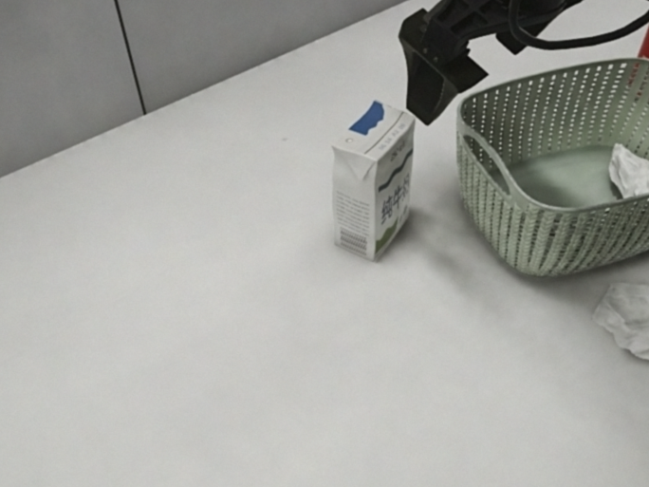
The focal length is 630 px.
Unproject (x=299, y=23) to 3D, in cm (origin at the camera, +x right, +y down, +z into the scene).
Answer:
(-2.9, -25.2, 72.0)

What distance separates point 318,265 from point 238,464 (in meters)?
0.171

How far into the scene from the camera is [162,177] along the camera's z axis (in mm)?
591

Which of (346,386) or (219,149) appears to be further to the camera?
(219,149)

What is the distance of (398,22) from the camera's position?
0.776 m

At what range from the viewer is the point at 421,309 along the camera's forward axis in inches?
19.04

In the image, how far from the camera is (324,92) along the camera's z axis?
2.224 feet

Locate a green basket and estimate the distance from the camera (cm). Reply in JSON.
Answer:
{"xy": [577, 199], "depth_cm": 55.5}

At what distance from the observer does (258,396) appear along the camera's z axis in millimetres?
438

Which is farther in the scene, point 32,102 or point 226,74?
point 226,74

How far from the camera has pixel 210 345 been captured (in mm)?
467

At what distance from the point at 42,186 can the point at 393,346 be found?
0.356 metres

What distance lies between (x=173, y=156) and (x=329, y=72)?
0.207m

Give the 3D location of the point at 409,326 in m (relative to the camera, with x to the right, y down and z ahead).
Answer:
(0.064, 0.062, 0.474)

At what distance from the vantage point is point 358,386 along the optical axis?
0.441 meters

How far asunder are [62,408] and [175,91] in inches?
13.98

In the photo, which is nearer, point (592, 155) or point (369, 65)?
point (592, 155)

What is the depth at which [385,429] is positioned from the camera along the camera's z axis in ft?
1.376
